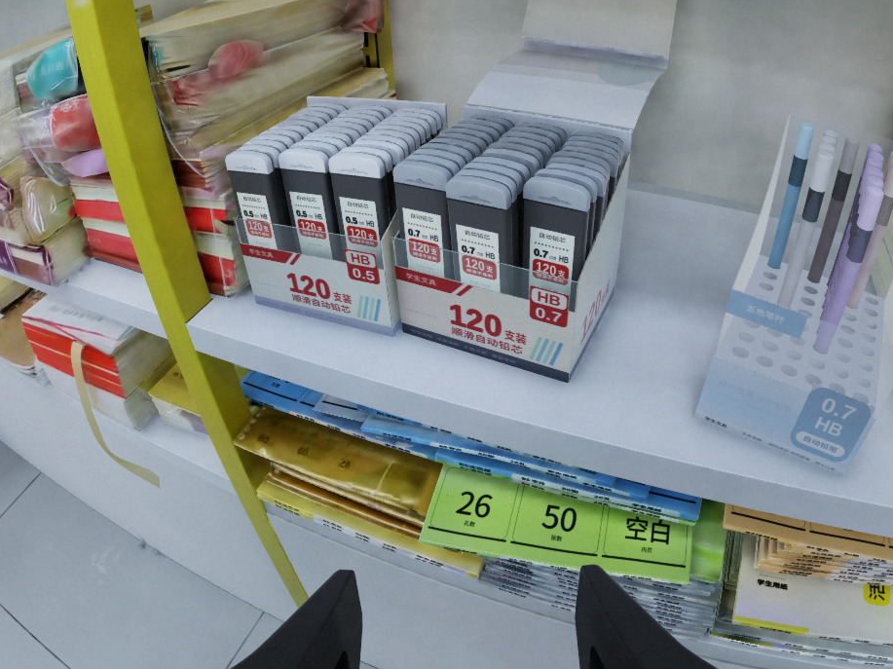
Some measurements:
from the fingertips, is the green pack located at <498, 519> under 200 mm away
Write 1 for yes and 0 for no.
0
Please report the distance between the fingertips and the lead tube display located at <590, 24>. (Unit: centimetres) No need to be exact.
41 cm
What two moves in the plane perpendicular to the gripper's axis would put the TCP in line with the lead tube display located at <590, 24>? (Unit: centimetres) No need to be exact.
9 cm right; 14 cm up
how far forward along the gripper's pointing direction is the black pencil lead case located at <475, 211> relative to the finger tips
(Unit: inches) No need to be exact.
9 in
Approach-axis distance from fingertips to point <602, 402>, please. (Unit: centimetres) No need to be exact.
21 cm
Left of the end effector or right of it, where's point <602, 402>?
right
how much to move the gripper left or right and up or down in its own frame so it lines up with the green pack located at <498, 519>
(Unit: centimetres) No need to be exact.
2 cm right; 18 cm down
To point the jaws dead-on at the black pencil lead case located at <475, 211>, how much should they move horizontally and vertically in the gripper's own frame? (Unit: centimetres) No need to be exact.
1 cm right; 3 cm up
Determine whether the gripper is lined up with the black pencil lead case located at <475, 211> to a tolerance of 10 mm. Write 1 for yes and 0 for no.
0
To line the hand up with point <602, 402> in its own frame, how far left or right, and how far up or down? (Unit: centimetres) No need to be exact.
8 cm right; 7 cm down
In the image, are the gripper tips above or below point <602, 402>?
below
